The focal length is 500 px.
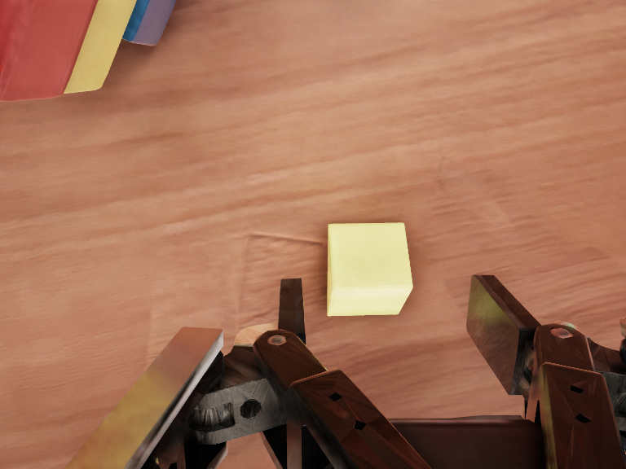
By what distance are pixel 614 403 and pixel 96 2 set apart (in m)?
0.151

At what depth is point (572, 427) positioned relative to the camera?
0.086 meters

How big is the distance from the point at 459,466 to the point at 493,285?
0.265ft

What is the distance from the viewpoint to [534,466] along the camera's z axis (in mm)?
86

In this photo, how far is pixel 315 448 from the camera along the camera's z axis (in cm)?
10.0

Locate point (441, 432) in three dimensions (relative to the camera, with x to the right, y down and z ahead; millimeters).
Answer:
(25, 38, 95)

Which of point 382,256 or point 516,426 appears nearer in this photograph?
point 516,426

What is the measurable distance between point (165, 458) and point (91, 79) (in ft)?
0.320

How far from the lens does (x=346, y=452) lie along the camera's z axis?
81 mm

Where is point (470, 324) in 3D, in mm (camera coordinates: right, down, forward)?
(53, 30, 167)

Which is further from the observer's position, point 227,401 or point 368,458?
point 227,401

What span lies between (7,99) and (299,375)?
0.079 metres

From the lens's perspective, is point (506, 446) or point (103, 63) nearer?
point (506, 446)

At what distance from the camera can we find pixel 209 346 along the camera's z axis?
0.366ft

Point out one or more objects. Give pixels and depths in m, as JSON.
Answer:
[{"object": "yellow triangular block", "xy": [382, 252], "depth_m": 0.187}]

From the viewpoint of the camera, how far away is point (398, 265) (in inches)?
7.27

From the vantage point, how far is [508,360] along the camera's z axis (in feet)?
0.453

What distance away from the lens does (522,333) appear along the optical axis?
131mm
